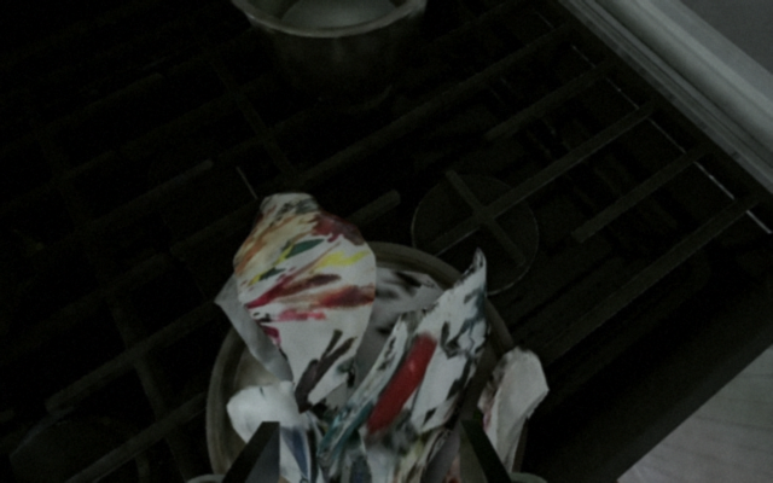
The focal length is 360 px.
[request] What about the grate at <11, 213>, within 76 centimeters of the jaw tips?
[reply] yep
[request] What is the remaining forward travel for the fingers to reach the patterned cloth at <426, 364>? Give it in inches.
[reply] about 0.8 inches
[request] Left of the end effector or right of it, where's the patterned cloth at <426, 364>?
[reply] right
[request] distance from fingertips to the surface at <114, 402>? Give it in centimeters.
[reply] about 25.9 centimeters
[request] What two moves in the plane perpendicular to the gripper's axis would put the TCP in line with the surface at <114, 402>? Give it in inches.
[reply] left 8.3 inches, down 1.8 inches
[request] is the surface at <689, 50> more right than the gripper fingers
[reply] yep
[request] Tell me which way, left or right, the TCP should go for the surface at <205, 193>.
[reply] left
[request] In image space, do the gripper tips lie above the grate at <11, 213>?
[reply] nope
